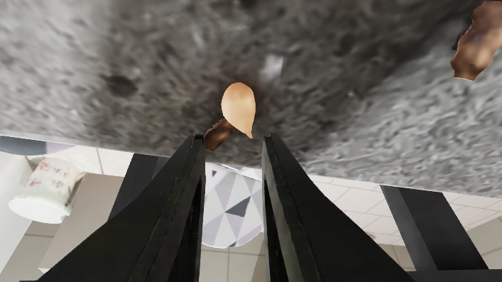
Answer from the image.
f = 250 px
the brown peel @ x=491, y=30 left-right relation to gripper: right
the garlic clove forward separation from the gripper tips along the gripper's axis (mm): 17
end effector tip to the spot at pixel x=424, y=221 distance (mm): 377
the brown peel @ x=491, y=30 forward offset from fingertips along the gripper's axis (mm): 23
